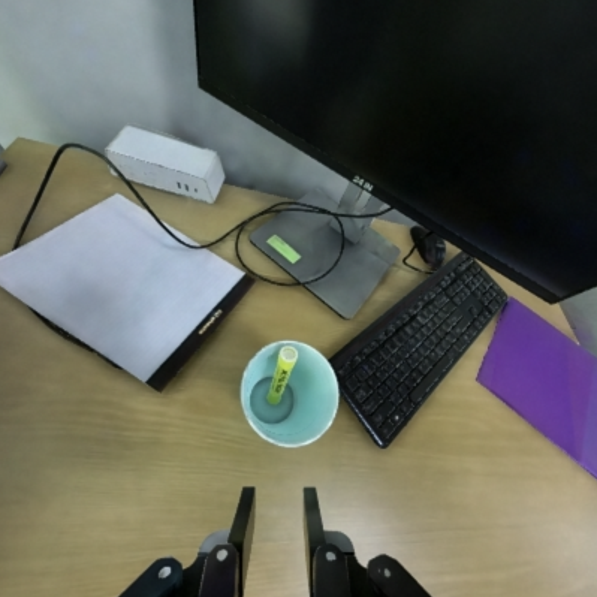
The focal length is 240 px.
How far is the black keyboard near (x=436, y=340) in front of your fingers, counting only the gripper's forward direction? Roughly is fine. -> 26 cm.
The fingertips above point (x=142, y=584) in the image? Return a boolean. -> True.
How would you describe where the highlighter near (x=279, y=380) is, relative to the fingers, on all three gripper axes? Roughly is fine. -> 0 cm to the left / 4 cm up / 13 cm forward.
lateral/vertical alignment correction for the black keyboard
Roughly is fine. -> 26 cm to the right / 8 cm up.
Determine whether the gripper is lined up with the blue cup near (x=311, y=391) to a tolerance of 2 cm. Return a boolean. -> False
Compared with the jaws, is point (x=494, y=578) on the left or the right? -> Right.
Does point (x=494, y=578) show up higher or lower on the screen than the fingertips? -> Lower.
